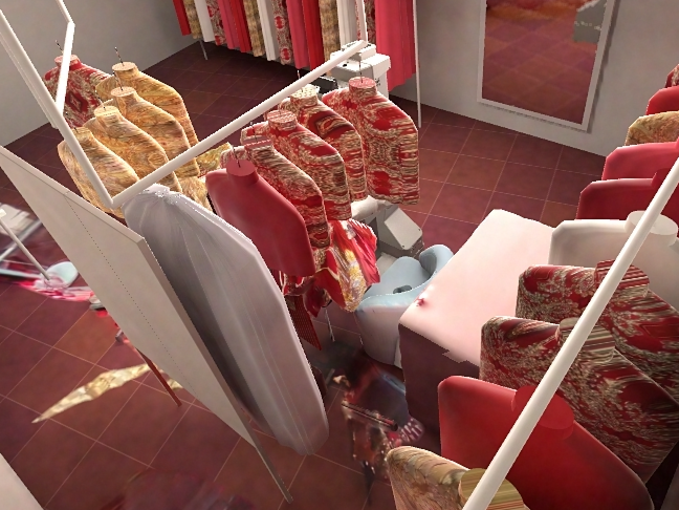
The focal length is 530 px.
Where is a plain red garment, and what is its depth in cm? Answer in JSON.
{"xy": [234, 188], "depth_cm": 162.4}
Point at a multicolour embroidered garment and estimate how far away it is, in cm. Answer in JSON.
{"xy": [340, 298], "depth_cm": 248.3}
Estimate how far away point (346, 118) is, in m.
1.96
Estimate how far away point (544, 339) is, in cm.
111.6
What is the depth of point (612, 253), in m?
1.32
